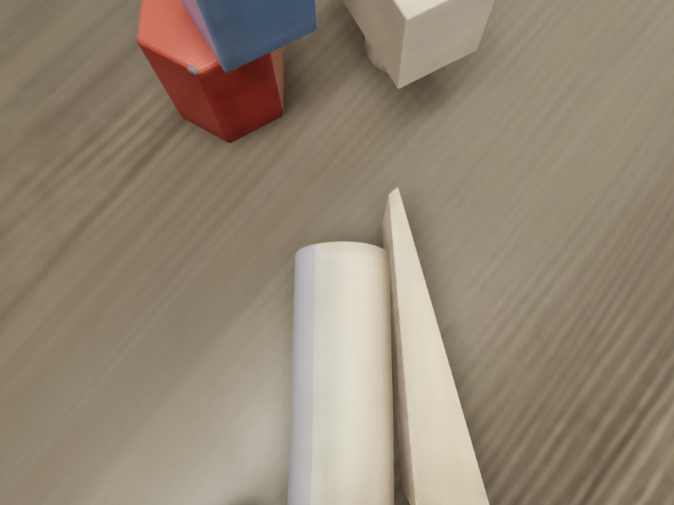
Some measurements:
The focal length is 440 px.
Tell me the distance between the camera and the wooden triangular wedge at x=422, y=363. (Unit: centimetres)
11.8 cm
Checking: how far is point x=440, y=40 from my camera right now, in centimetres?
12.7 cm
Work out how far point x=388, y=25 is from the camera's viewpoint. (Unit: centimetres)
12.4 cm
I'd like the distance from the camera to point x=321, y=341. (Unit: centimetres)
12.0 cm
